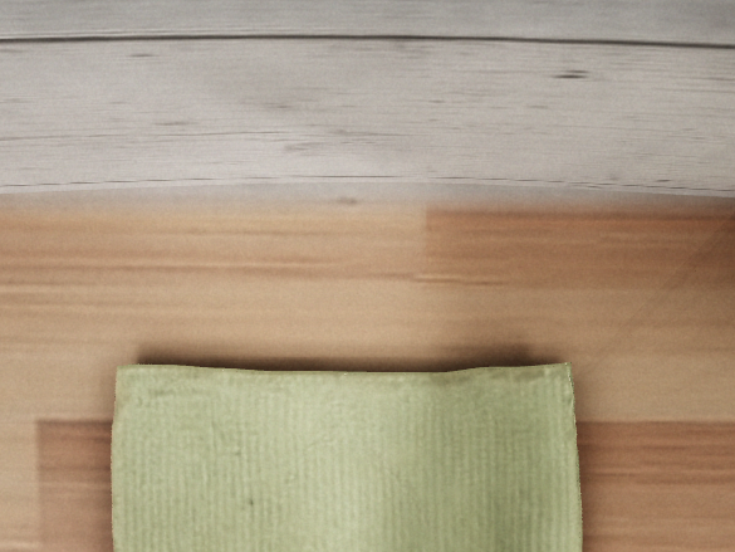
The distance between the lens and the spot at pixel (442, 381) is 19.7 centimeters.
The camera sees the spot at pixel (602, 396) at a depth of 20.4 centimeters.
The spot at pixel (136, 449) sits 19.8 centimeters from the camera.
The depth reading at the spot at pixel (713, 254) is 20.4 centimeters.
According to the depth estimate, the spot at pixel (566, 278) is 20.5 centimeters from the camera.
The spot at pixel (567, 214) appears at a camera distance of 20.5 centimeters.
